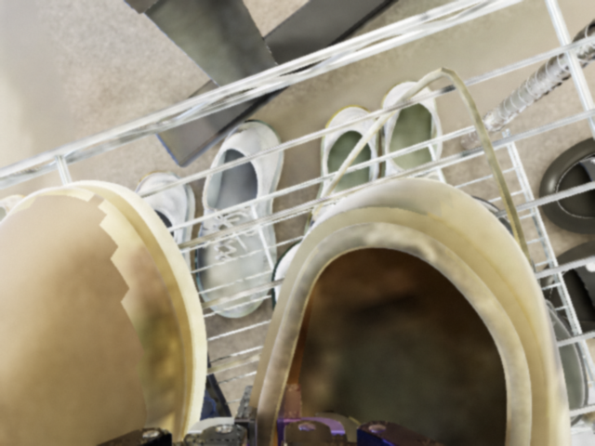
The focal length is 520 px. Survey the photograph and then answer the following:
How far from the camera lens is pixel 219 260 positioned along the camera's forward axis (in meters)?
0.77

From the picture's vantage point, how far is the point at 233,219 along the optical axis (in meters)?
0.73

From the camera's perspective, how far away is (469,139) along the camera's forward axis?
0.74 m

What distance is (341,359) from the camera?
0.20 m

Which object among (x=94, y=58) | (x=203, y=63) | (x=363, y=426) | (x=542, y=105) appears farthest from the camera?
(x=94, y=58)

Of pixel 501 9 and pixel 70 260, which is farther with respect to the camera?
pixel 501 9

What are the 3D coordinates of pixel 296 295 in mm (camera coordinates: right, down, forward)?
(0, 21, 147)

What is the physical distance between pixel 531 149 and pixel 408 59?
22.8 cm

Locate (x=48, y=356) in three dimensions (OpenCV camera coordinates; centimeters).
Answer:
(-8.8, 4.7, 18.4)

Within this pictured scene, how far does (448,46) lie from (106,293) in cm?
73.6

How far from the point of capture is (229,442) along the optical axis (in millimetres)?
132

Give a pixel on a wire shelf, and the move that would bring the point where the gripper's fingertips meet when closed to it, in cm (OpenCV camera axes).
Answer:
(203, 110), offset (-3.9, -12.3, 8.1)

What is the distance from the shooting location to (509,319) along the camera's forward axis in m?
0.14

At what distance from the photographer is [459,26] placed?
794 mm

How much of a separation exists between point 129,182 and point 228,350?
0.32m

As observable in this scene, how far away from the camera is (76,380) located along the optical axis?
184mm

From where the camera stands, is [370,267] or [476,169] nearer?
[370,267]

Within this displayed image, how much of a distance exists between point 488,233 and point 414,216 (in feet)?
0.09
